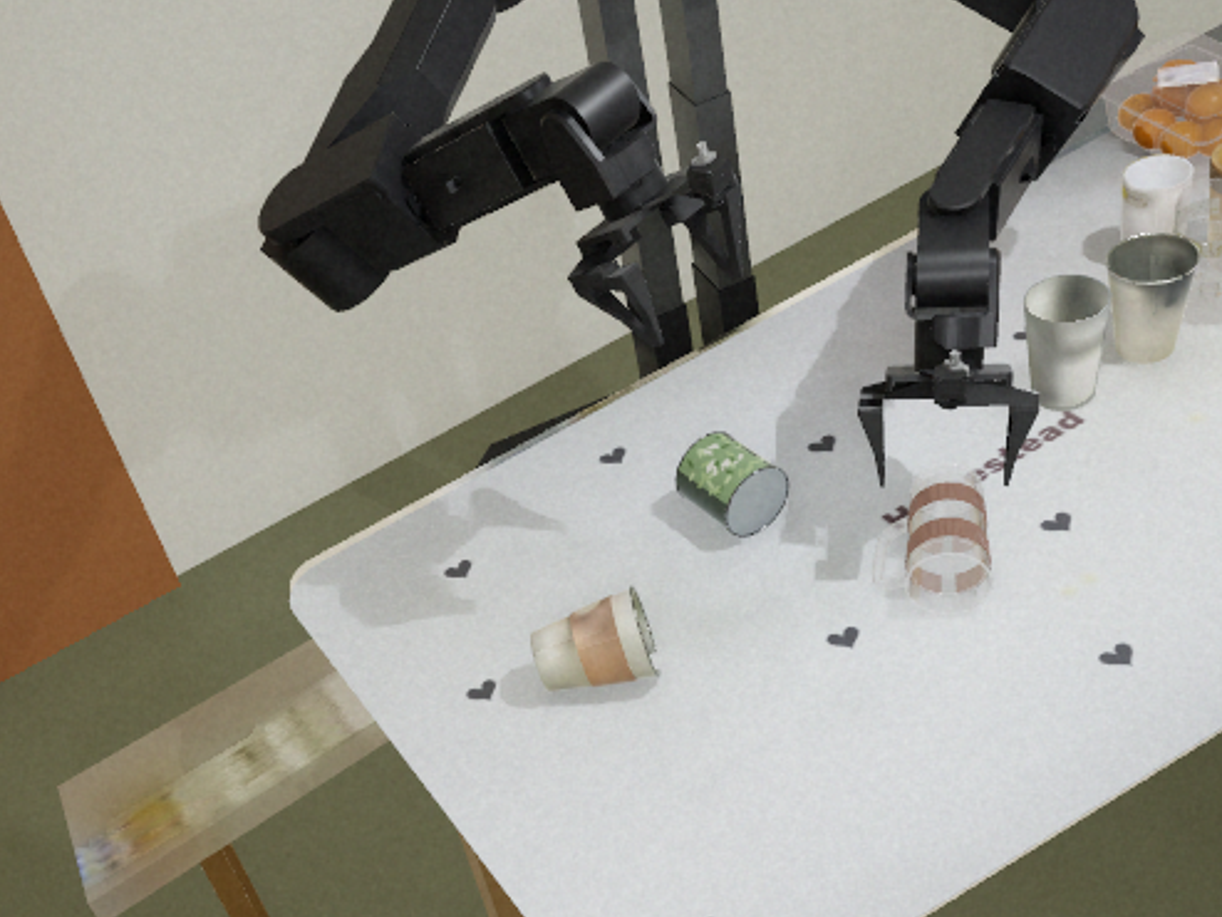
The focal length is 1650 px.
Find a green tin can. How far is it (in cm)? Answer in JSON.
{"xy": [705, 482], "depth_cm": 154.6}
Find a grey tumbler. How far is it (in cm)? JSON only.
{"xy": [1074, 330], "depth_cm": 149.4}
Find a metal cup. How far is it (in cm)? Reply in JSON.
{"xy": [1138, 281], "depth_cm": 158.5}
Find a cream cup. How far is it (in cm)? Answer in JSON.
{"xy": [558, 648], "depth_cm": 144.9}
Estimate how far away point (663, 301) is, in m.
2.06
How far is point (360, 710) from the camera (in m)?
1.87
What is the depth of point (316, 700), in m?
1.90
